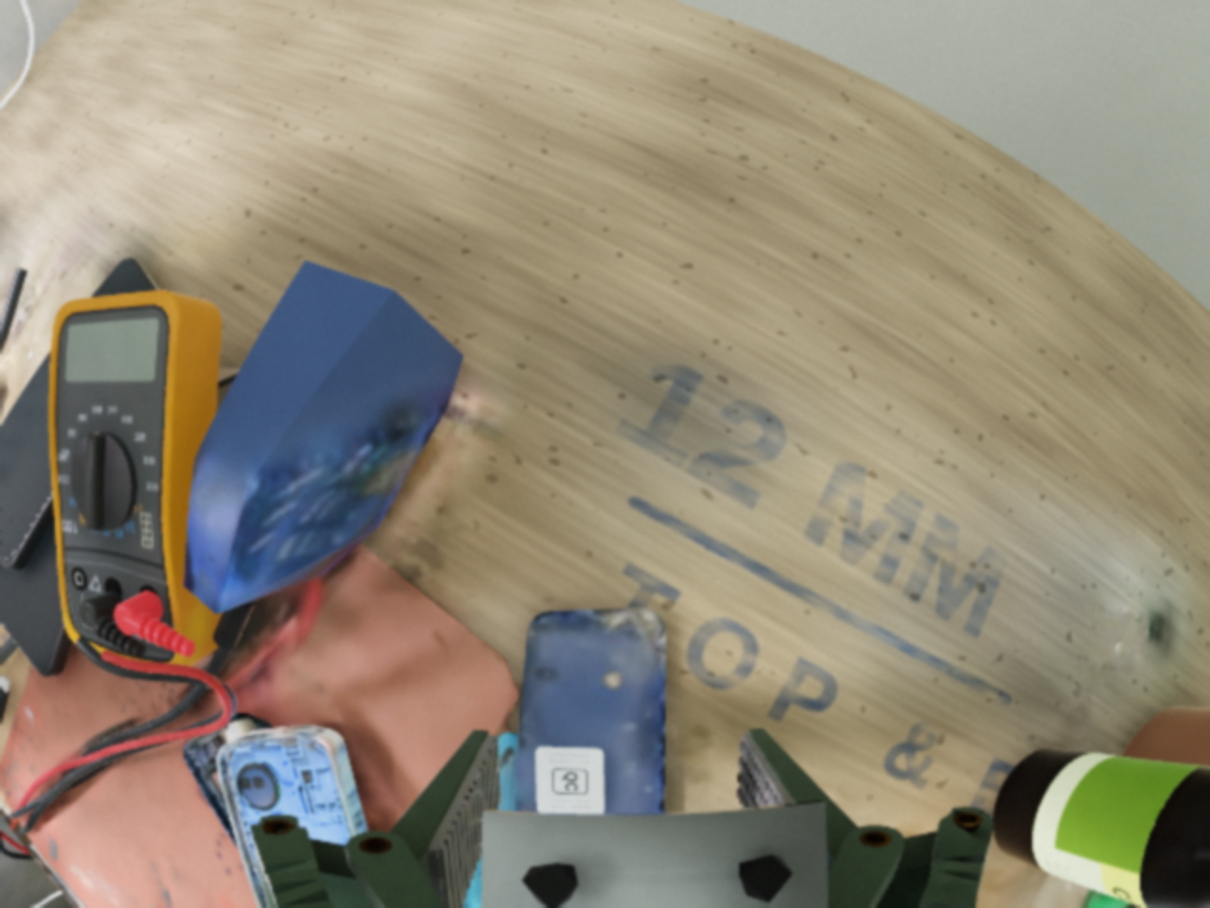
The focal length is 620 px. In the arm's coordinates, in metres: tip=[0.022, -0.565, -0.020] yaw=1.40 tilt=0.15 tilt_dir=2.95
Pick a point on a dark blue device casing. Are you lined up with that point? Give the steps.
Dark blue device casing: at (619, 734)
Going straight down, the gripper lands at: (615, 734)
Error right in the picture ≈ 0.001 m
Error up in the picture ≈ -0.001 m
Picture right, in the arm's axes = (cos(yaw), sin(yaw)) = (cos(1.40), sin(1.40)) = (0.170, 0.985)
Picture up, in the arm's axes = (-sin(yaw), cos(yaw)) = (-0.985, 0.170)
Move = error right * picture right + error up * picture up = 0.001 * (0.170, 0.985) + (-0.001) * (-0.985, 0.170) = (0.001, 0.001) m
Target = tip + move = (0.022, -0.565) + (0.001, 0.001) = (0.023, -0.564) m
Distance to move = sqrt(0.001^2 + 0.001^2) = 0.001 m
Lined up (within 0.02 m)? 0.001 < 0.02, so yes
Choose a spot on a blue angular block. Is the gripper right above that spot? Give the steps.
Blue angular block: at (335, 430)
Going straight down, the gripper lands at: (615, 734)
Error right in the picture ≈ -0.097 m
Error up in the picture ≈ 0.105 m
Picture right, in the arm's axes = (cos(yaw), sin(yaw)) = (cos(1.40), sin(1.40)) = (0.170, 0.985)
Picture up, in the arm's axes = (-sin(yaw), cos(yaw)) = (-0.985, 0.170)
Move = error right * picture right + error up * picture up = -0.097 * (0.170, 0.985) + 0.105 * (-0.985, 0.170) = (-0.120, -0.078) m
Target = tip + move = (0.022, -0.565) + (-0.120, -0.078) = (-0.098, -0.643) m
Distance to move = sqrt((-0.120)^2 + (-0.078)^2) = 0.143 m
Lined up (within 0.02 m)? 0.143 >= 0.02, so no
